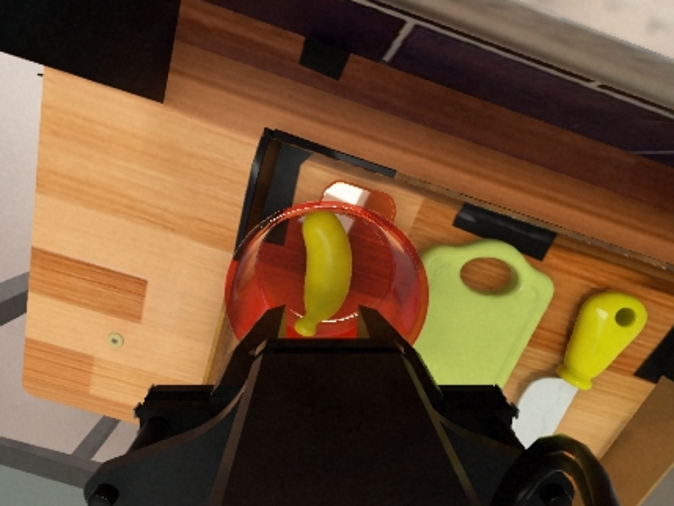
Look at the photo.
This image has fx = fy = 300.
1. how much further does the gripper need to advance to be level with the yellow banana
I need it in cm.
2.5 cm
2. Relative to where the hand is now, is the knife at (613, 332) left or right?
right
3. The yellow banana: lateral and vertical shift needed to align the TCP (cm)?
0.7 cm to the right, 1.4 cm up
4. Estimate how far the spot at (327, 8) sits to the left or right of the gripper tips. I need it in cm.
0.2 cm to the right
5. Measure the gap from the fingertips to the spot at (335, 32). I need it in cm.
12.7 cm
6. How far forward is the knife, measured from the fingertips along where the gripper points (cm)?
3.2 cm
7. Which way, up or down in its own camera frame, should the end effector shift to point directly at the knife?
down
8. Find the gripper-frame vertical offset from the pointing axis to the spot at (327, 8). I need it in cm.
12.4 cm up
